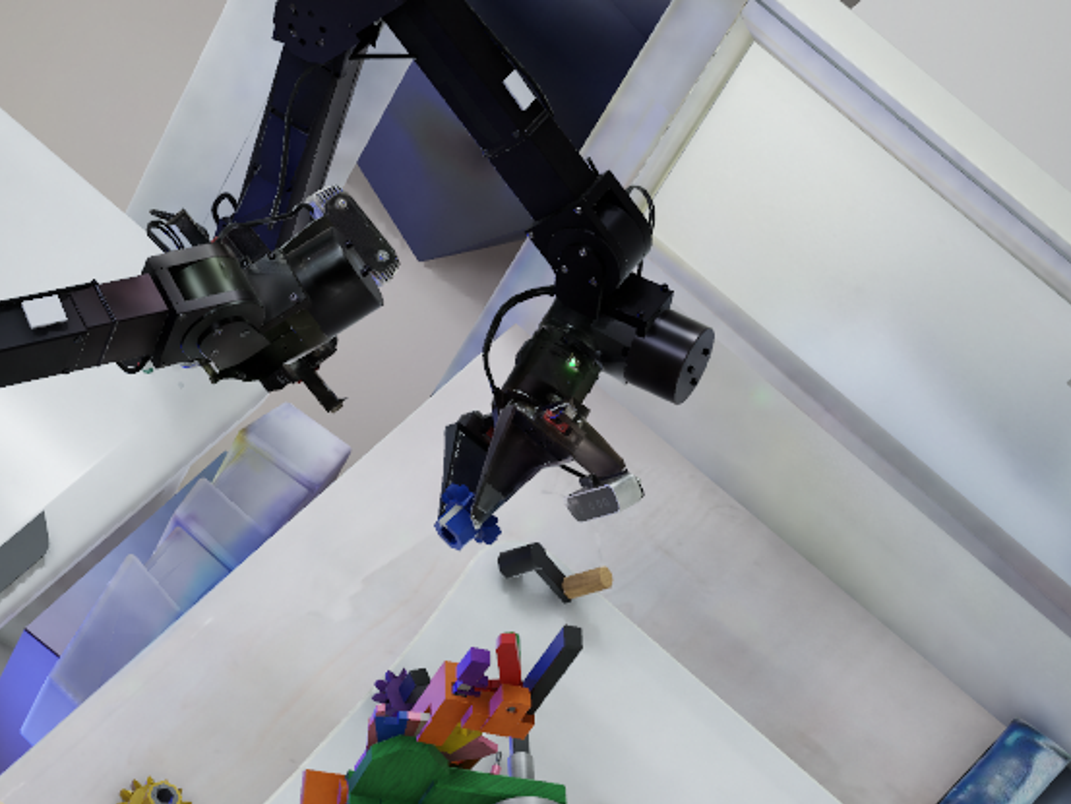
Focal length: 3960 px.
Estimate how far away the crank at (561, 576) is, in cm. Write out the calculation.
Physical size ≈ 8.1 cm
Edge pixels: (499, 555), (601, 590)
Size in the image = √((601 - 499)² + (590 - 555)²) = 108 px
Distance = focal length × physical size / size in the image = 3960 × 8.1 / 108 = 297.0 cm
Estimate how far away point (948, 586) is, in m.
3.092
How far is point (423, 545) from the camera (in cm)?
303.6
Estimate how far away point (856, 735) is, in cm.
308.0
